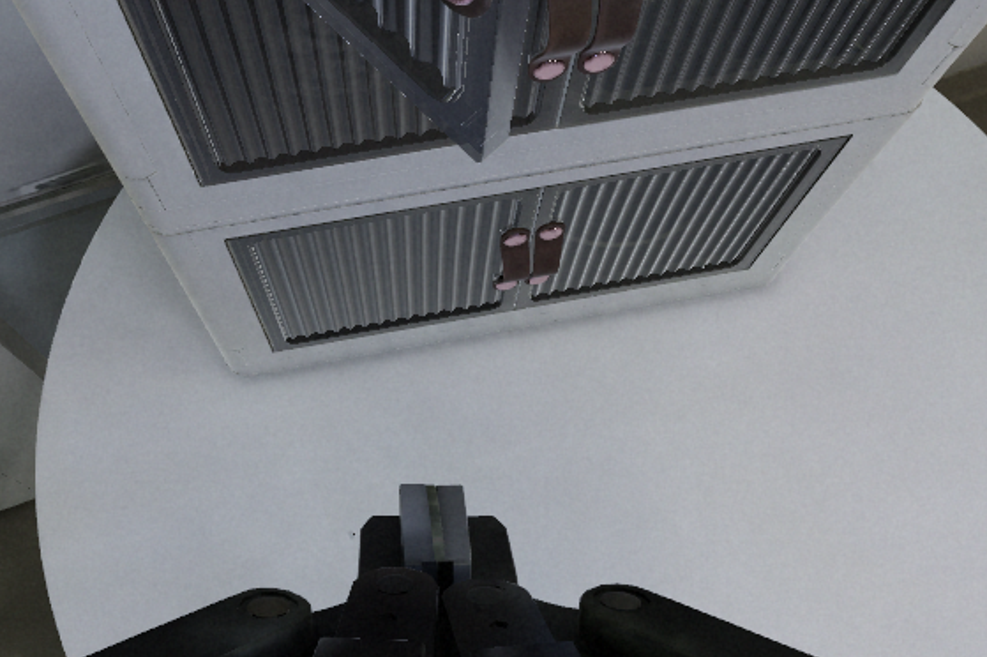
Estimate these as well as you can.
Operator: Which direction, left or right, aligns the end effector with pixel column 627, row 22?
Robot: right
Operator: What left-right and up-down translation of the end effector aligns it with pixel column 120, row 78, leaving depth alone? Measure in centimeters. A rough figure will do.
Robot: 14 to the left; 9 up
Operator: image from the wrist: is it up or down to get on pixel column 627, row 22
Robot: up
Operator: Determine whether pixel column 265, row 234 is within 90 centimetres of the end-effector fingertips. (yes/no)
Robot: yes
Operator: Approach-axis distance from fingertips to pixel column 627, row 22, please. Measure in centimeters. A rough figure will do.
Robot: 30
